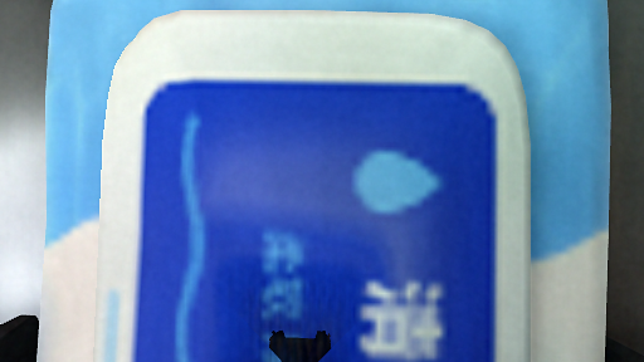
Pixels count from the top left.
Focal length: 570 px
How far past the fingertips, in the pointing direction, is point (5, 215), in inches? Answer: 0.7 in
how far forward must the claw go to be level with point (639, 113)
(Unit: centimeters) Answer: 2.9 cm
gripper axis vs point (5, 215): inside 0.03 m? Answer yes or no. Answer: No
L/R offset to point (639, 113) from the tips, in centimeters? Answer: Right by 7.1 cm
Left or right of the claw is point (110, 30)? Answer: Left
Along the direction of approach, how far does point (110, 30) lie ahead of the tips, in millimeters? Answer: 6 mm
